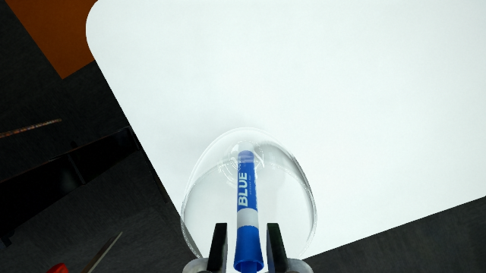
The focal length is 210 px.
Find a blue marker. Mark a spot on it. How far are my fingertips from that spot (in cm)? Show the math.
Where the fingertips would meet: pixel (246, 235), depth ≈ 13.8 cm
Blue marker: pixel (248, 213), depth ≈ 15.4 cm
Ahead = object depth - fingertip depth = 15.4 - 13.8 = 1.6 cm
Right of the fingertips ≈ 0.2 cm
Down from the fingertips ≈ -0.8 cm
Straight-line distance = sqrt(ahead^2 + right^2 + down^2) = sqrt(1.6^2 + 0.2^2 + (-0.8)^2) = 1.8 cm
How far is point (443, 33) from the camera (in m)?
0.207
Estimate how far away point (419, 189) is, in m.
0.251
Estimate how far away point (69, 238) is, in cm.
101.2
